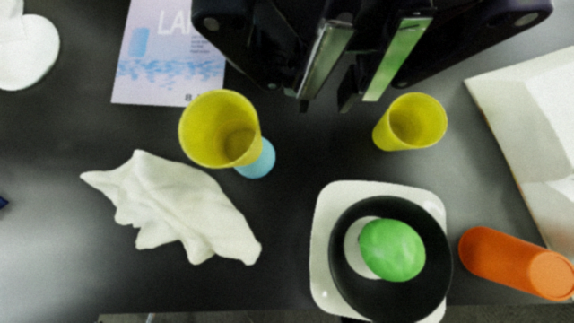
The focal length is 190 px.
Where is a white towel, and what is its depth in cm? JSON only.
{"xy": [209, 220], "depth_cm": 26.4}
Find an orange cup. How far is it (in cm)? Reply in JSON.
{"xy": [484, 253], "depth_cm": 26.6}
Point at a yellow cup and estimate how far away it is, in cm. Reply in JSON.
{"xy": [213, 126], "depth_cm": 22.6}
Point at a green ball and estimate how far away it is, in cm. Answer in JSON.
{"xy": [404, 254], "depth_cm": 22.7}
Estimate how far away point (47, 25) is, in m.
0.403
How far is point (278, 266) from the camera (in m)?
0.314
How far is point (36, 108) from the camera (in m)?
0.381
